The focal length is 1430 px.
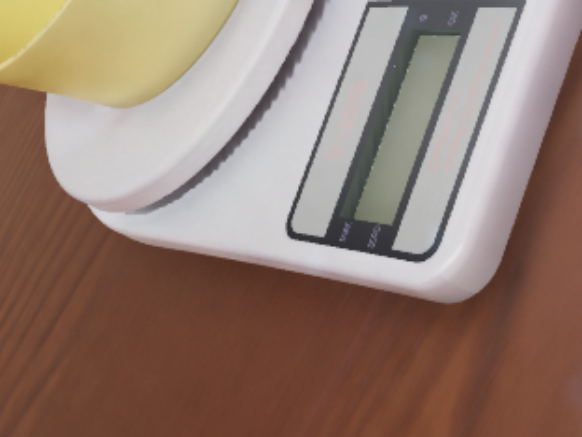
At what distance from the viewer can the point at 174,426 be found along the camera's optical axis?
0.423 meters

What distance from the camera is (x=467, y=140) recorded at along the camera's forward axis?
34.0 cm

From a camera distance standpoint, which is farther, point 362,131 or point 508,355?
point 362,131

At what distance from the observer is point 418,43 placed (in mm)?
371

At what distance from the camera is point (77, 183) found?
0.447 m

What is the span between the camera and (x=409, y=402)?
345 millimetres

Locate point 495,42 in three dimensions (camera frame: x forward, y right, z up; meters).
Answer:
(0.345, 0.049, 0.042)

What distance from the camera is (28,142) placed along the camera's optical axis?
1.943 feet

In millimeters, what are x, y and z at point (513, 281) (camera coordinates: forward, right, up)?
(333, 52, -15)

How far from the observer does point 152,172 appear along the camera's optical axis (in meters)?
0.411

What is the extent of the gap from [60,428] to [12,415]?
0.127ft

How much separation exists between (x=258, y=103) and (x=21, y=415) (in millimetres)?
164

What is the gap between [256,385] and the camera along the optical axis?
39.8 cm

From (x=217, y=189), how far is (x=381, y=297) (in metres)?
0.065

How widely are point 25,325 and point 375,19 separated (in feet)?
0.697

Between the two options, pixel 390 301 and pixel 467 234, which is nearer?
pixel 467 234

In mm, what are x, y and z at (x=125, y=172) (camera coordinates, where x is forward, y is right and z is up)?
(424, -49, 14)

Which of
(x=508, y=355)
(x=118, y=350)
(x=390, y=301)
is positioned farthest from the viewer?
(x=118, y=350)

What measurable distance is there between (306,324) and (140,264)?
10.3cm

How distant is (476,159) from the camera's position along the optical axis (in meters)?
0.336

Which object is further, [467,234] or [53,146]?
[53,146]

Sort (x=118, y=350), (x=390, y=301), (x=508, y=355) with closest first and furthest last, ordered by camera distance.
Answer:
(x=508, y=355) → (x=390, y=301) → (x=118, y=350)
